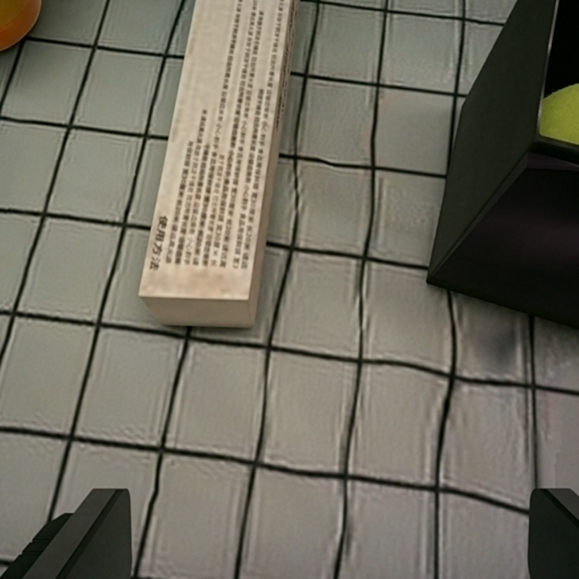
Q1. how far from the long white box at 222,230 are the gripper tips right now
Round it.
A1. 12 centimetres

Q2. how far should the hand go to the side and up or down to be in front of the spot at 146,301
Round it.
A2. Left: 6 centimetres; up: 4 centimetres

Q3. How far away is the spot at 314,109 from the hand's fingertips? Round it.
A3. 21 centimetres

Q4. distance left right from fingers to the spot at 208,397? Round it.
A4. Left: 4 centimetres

Q5. From where this photo was taken, how far away is the spot at 146,301? Round it.
A5. 22 centimetres

